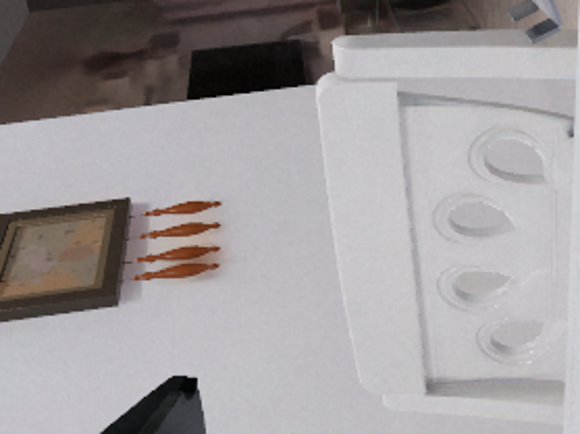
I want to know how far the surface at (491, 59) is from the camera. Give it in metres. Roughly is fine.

I'd say 0.64 metres.

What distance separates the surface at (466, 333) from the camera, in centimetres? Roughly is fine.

Roughly 81 centimetres from the viewpoint.

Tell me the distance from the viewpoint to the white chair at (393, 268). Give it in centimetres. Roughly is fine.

Maybe 77 centimetres.

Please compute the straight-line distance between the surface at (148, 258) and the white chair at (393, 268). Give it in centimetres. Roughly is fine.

Estimated: 67 centimetres.

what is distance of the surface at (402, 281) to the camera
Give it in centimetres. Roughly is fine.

About 78 centimetres from the camera.

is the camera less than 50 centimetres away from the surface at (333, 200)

No.

